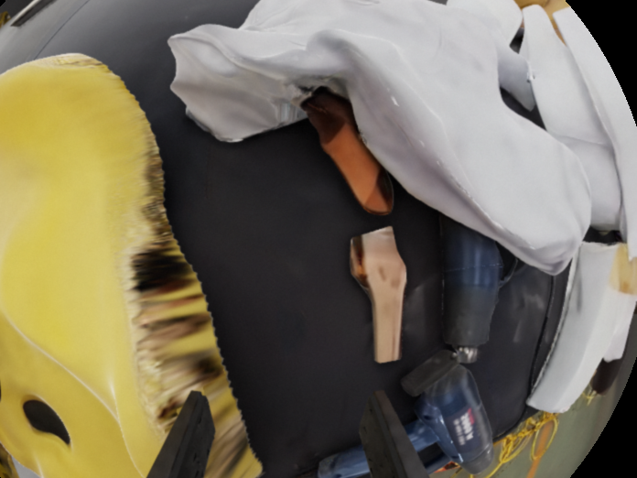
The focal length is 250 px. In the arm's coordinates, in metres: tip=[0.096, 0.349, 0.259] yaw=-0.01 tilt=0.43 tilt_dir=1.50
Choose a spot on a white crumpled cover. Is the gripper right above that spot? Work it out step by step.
White crumpled cover: at (466, 140)
Spot straight below the gripper: (281, 342)
Offset right in the picture ≈ 0.220 m
Offset up in the picture ≈ 0.220 m
Picture right, in the arm's axes = (cos(yaw), sin(yaw)) = (cos(-0.01), sin(-0.01)) = (1.000, -0.010)
Picture up, in the arm's axes = (-sin(yaw), cos(yaw)) = (0.010, 1.000)
Move = offset right × picture right + offset up × picture up = 0.220 × (1.000, -0.010) + 0.220 × (0.010, 1.000) = (0.222, 0.218) m
Goal = tip + move = (0.096, 0.349) + (0.222, 0.218) = (0.318, 0.567) m
Length of the move = √(0.222² + 0.218²) = 0.311 m
Lined up (within 0.02 m)? 0.311 ≥ 0.02, so no
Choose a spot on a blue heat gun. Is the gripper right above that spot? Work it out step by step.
Blue heat gun: at (452, 413)
Spot straight below the gripper: (281, 342)
Offset right in the picture ≈ 0.178 m
Offset up in the picture ≈ -0.086 m
Picture right, in the arm's axes = (cos(yaw), sin(yaw)) = (cos(-0.01), sin(-0.01)) = (1.000, -0.010)
Picture up, in the arm's axes = (-sin(yaw), cos(yaw)) = (0.010, 1.000)
Move = offset right × picture right + offset up × picture up = 0.178 × (1.000, -0.010) + (-0.086) × (0.010, 1.000) = (0.177, -0.088) m
Goal = tip + move = (0.096, 0.349) + (0.177, -0.088) = (0.273, 0.261) m
Length of the move = √(0.177² + (-0.088)²) = 0.198 m
Lined up (within 0.02 m)? 0.198 ≥ 0.02, so no
